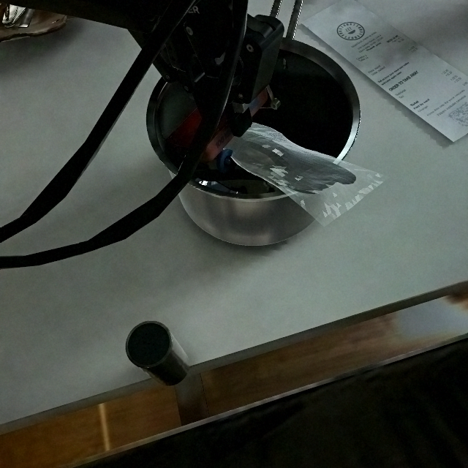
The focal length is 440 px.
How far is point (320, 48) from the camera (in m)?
0.534
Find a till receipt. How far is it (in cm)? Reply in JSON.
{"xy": [404, 56], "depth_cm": 51.7}
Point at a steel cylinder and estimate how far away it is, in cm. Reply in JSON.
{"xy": [151, 341], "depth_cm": 30.0}
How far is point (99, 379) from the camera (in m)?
0.369
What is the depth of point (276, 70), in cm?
41.7
